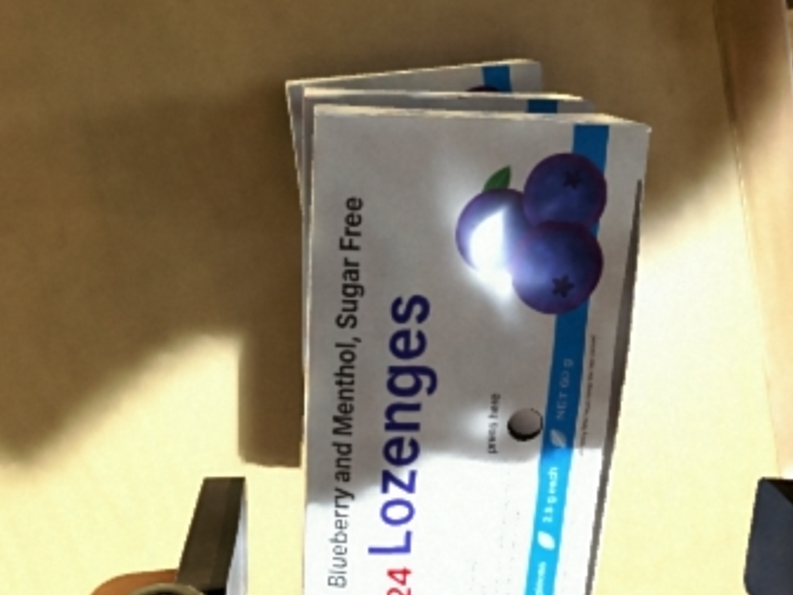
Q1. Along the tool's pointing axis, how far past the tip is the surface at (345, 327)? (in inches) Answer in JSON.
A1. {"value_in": 1.0}

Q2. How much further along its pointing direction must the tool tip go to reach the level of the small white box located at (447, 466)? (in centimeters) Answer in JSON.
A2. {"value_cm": 2.3}

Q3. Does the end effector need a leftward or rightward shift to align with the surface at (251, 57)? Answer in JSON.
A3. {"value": "left"}

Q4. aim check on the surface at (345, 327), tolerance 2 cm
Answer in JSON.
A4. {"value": false}

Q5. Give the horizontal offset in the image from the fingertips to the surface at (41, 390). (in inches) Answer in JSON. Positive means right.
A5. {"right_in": -4.6}

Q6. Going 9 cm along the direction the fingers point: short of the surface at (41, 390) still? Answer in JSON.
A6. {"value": true}

